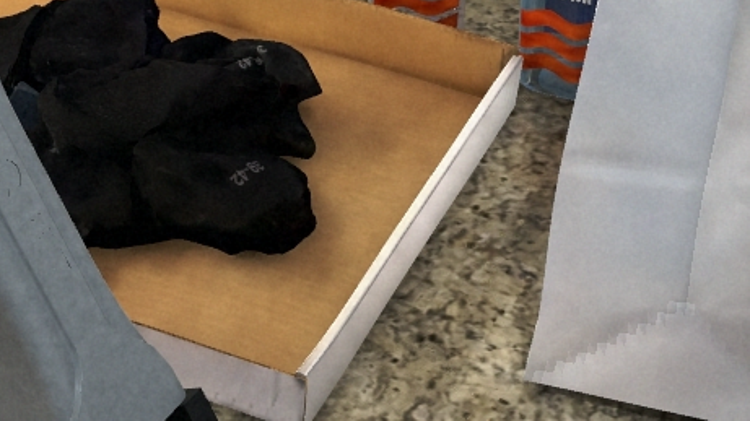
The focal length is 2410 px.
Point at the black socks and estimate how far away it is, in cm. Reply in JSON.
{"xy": [200, 90], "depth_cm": 137.0}
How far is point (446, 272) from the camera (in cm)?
133.1
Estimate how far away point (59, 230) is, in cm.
88.6
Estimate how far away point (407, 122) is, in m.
1.436
